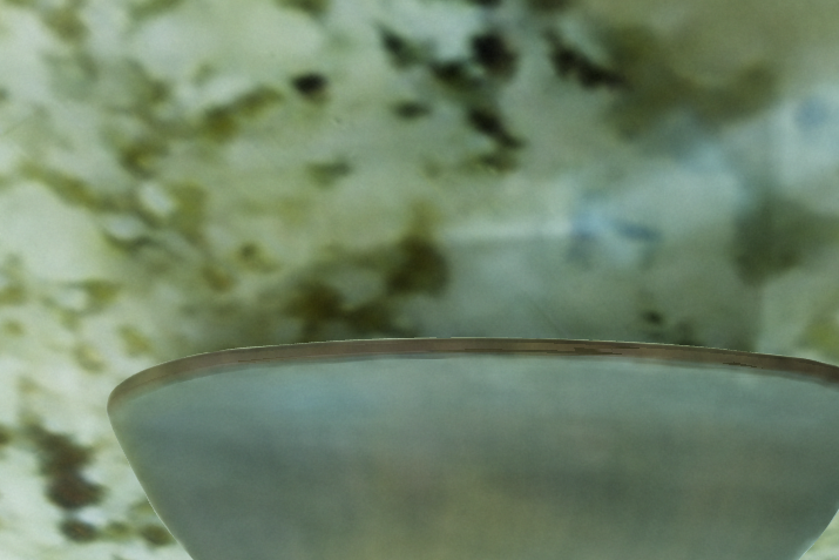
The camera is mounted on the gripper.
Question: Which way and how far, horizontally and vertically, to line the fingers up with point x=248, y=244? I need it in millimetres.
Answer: 25 to the left, 5 up

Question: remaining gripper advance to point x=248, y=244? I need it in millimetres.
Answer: 28

